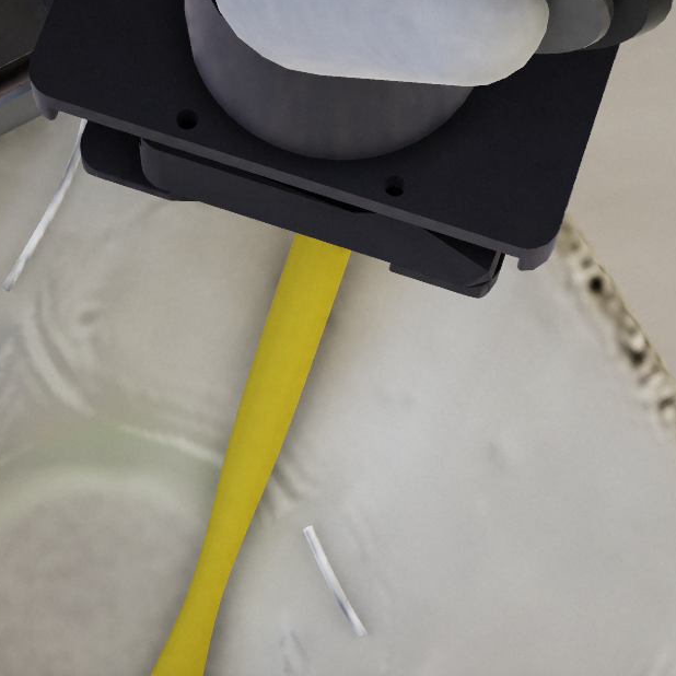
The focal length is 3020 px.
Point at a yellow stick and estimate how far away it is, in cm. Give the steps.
Location: (254, 439)
Edges: (225, 454), (272, 470)
Apparent span = sqrt((272 - 225)**2 + (470 - 454)**2) = 50 px
True span ~ 1.1 cm
Distance from the camera = focal length * true span / apparent span = 3020 * 1.1 / 50 = 66.4 cm
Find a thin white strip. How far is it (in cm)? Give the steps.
Location: (311, 535)
Edges: (306, 528), (362, 637)
Apparent span = sqrt((362 - 306)**2 + (637 - 528)**2) = 123 px
True span ~ 2.7 cm
Distance from the camera = focal length * true span / apparent span = 3020 * 2.7 / 123 = 66.3 cm
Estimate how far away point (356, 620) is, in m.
0.643
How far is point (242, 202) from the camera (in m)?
0.573
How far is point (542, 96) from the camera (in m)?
0.559
